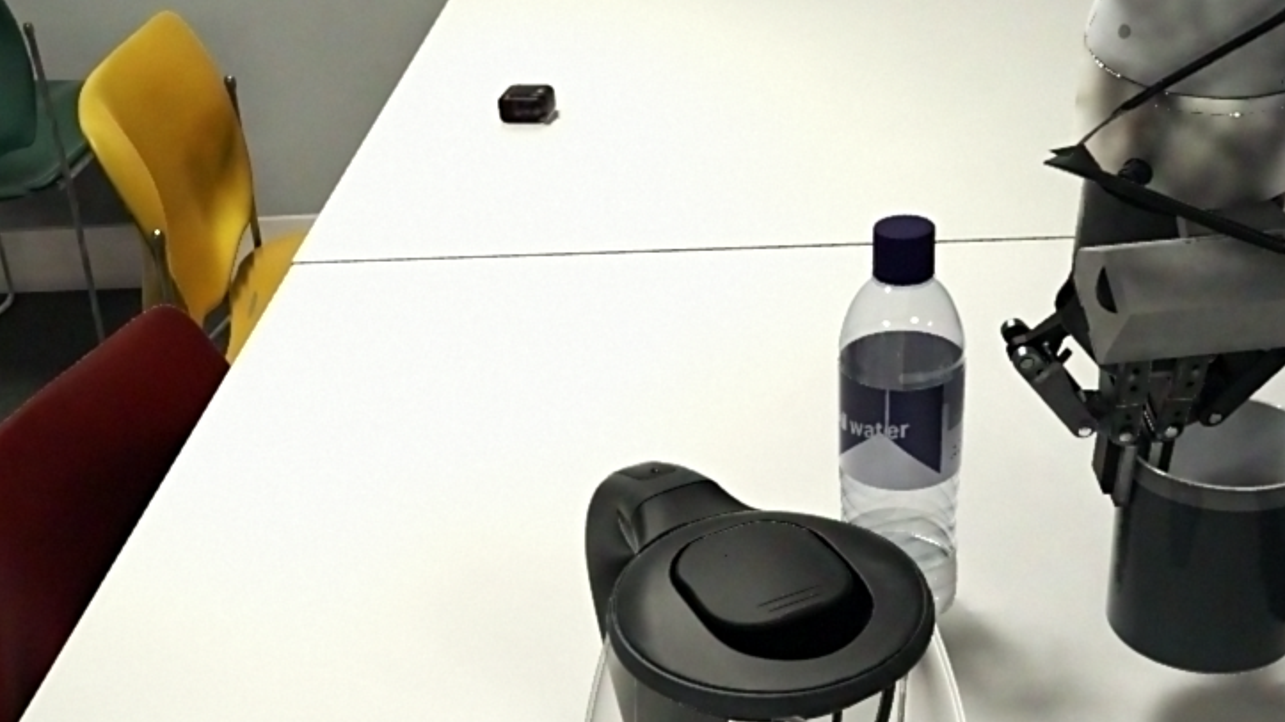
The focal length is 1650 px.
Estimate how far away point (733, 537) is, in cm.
57.7
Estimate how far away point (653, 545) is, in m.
0.59
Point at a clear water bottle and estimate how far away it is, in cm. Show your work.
Location: (919, 466)
Endpoints: (839, 447), (963, 447)
Size in pixels = 963 - 839 = 124 px
Real size ≈ 6.1 cm
Distance from the camera = focal length × real size / size in pixels = 1650 × 6.1 / 124 = 81.2 cm
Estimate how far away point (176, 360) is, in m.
1.24
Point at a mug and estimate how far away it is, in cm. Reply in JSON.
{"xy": [1229, 500], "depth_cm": 70.4}
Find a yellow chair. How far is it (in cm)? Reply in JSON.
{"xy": [167, 112], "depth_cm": 190.6}
